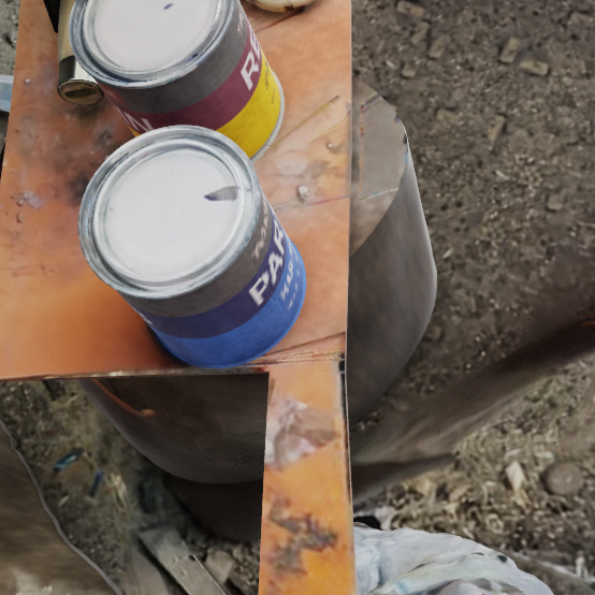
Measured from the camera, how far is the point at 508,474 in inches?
36.62

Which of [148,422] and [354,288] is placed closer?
[354,288]

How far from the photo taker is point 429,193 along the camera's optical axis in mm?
1022

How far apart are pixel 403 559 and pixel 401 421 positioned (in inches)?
5.81

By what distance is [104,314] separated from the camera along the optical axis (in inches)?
28.08

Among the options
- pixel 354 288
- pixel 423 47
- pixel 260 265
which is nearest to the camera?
pixel 260 265

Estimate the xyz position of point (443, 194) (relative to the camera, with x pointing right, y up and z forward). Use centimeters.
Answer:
(12.8, 9.0, 101.9)

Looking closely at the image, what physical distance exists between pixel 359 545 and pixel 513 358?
0.697 ft

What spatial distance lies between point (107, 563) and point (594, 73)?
1.958ft

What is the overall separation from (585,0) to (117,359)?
59.4 centimetres

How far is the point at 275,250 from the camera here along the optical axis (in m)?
0.625

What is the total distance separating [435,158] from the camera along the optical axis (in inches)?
40.58

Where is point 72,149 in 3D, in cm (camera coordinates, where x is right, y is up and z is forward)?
(-15.0, 9.8, 77.3)

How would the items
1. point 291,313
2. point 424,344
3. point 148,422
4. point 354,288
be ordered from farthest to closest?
1. point 424,344
2. point 148,422
3. point 354,288
4. point 291,313

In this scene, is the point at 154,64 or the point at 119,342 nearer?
the point at 154,64

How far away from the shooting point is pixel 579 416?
934mm

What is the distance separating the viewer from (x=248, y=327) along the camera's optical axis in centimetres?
64.1

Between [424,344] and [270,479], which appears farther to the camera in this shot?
[424,344]

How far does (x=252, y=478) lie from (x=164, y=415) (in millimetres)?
177

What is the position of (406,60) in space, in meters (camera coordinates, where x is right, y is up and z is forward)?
(0.100, 0.218, 1.065)

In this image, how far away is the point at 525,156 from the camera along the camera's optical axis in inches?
39.99

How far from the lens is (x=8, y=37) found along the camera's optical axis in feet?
3.783

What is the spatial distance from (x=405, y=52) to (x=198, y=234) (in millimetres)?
535
